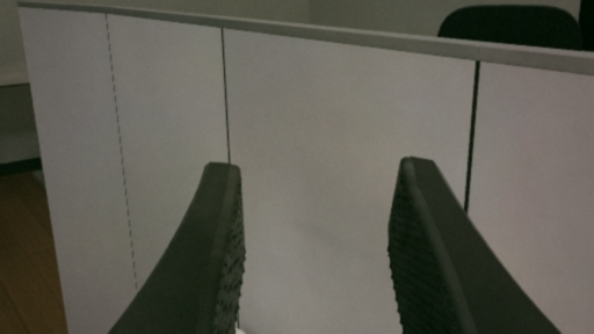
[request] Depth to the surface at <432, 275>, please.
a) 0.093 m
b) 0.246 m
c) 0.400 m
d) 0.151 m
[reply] a
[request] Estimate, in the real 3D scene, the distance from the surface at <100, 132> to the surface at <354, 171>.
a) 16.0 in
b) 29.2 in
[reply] b
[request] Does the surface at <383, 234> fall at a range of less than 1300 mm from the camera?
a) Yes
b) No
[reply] a
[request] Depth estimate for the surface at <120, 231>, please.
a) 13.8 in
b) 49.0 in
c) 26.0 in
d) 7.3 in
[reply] b
